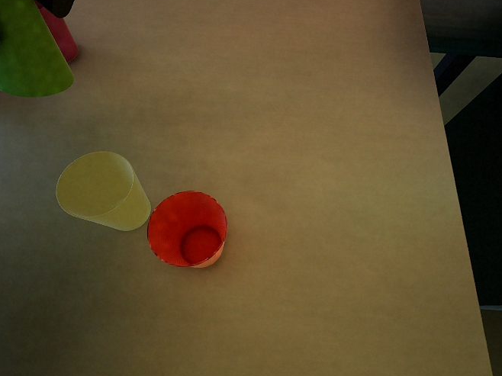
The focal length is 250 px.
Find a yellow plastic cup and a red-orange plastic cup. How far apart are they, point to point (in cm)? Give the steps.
Yellow plastic cup: pixel (98, 181), depth ≈ 29.6 cm
Red-orange plastic cup: pixel (187, 239), depth ≈ 31.7 cm
Offset across the image ≈ 12.3 cm
Depth offset = 31.7 - 29.6 = 2.1 cm
Total distance = √(offset across the image² + depth offset²) = √(12.3² + 2.1²) = 12.5 cm
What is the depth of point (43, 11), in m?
0.353
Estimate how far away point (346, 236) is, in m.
0.328
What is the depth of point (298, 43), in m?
0.462
